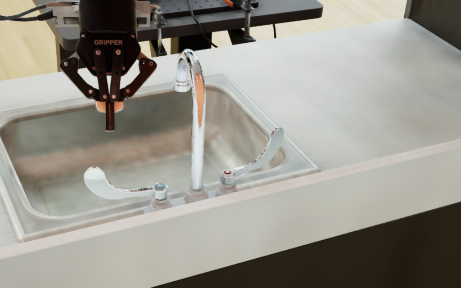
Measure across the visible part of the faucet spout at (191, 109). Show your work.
True size ≈ 19.4 cm
Endpoints: (184, 49), (201, 187)
Apparent size = √((201 - 184)² + (187 - 49)²) = 139 px
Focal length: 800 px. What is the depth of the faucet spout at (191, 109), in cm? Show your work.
Distance = focal length · true size / apparent size = 800 · 19.4 / 139 = 111.7 cm
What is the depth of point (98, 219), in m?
1.12
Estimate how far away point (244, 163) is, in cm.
144.0
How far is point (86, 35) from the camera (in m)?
1.03
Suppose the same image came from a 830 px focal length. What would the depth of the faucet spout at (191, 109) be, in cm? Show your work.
Distance = focal length · true size / apparent size = 830 · 19.4 / 139 = 115.8 cm
